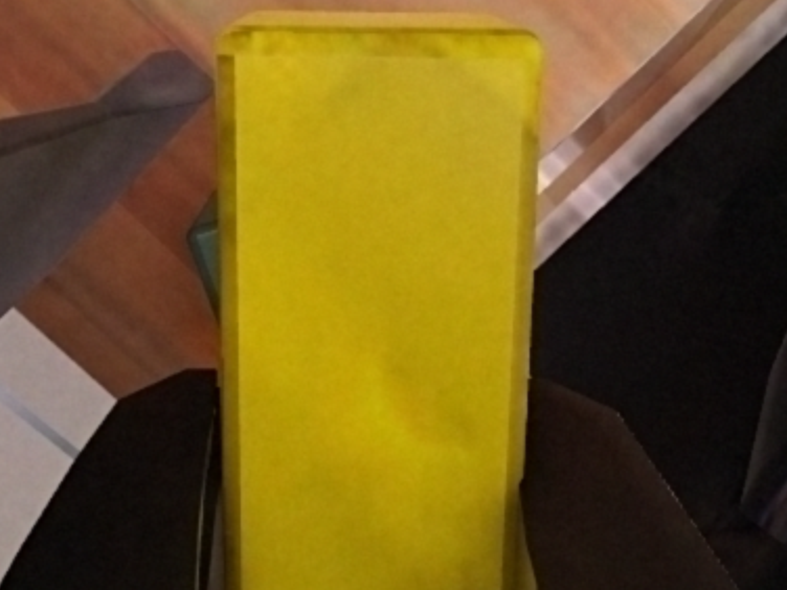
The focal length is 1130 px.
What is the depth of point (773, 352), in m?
0.401
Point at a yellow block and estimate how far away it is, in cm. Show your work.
Position in the image: (405, 275)
Endpoints: (220, 331), (529, 334)
Apparent span = √((529 − 220)² + (334 − 331)²) = 309 px
Actual span ≈ 2.8 cm
Distance = focal length × actual span ÷ apparent span = 1130 × 2.8 ÷ 309 = 10.2 cm
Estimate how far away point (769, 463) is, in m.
0.333
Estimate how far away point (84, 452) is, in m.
0.105
